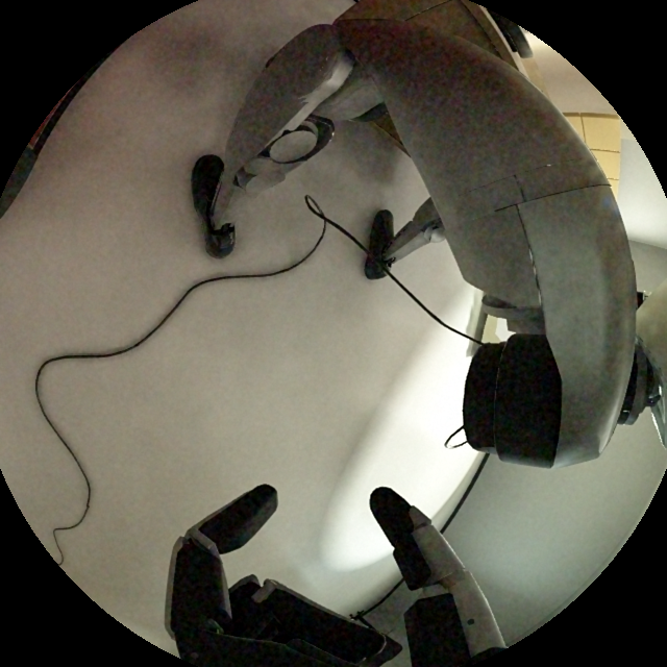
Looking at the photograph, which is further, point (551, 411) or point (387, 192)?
point (387, 192)

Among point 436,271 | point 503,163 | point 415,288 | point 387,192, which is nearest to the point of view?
point 503,163

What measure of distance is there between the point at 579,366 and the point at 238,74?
0.714 metres

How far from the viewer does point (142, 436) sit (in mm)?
380

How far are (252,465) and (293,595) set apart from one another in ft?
1.958

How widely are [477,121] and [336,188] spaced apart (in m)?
0.539

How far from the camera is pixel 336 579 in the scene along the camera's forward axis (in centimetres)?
112.9

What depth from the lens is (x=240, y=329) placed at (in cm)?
48.1

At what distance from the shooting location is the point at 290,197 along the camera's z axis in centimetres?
47.6

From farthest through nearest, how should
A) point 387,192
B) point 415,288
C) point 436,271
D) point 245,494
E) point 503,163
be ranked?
point 436,271
point 415,288
point 387,192
point 245,494
point 503,163

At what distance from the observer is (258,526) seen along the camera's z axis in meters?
0.083

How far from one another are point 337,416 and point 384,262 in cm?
45.7

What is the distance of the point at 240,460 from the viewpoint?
0.538m

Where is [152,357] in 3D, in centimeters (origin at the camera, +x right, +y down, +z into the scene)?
(-34.1, 4.6, 38.0)

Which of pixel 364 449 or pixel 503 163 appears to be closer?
pixel 503 163

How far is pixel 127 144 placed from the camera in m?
0.243

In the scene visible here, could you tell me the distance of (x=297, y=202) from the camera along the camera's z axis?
1.604ft

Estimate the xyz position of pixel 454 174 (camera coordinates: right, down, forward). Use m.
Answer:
(0.057, -0.074, 0.089)

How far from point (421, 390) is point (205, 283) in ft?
2.944

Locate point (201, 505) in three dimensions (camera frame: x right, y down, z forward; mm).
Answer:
(-354, 463, 486)

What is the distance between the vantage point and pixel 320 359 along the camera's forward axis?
2.043 ft

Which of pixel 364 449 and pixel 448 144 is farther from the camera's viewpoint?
pixel 364 449

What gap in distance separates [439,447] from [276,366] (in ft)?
4.209
